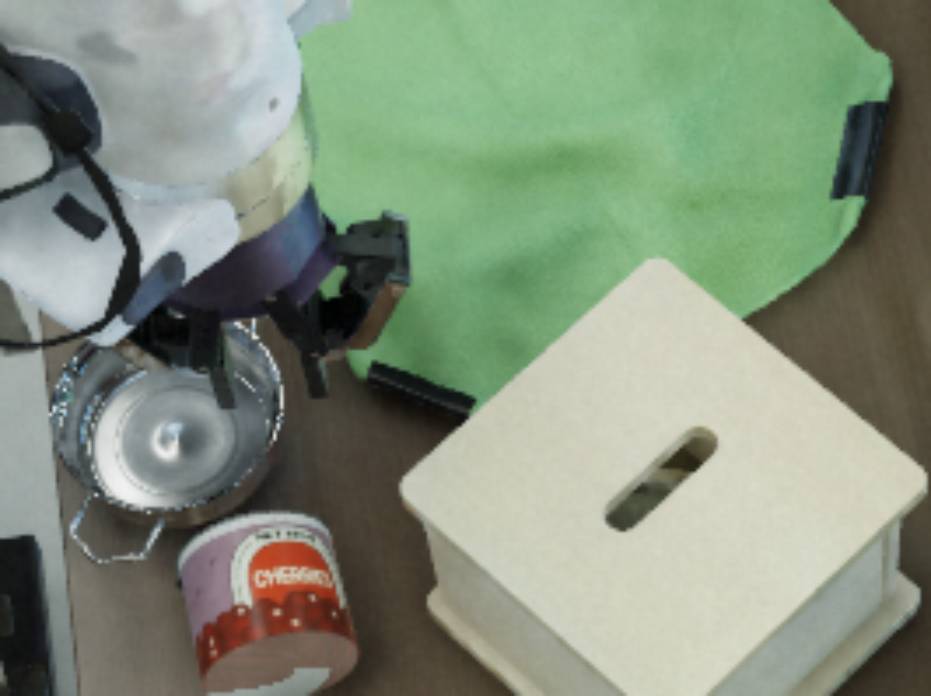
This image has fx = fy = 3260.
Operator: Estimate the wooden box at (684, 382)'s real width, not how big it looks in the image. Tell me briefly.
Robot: Somewhere near 0.6ft.
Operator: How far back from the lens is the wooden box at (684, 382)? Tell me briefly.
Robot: Somewhere near 4.2ft.
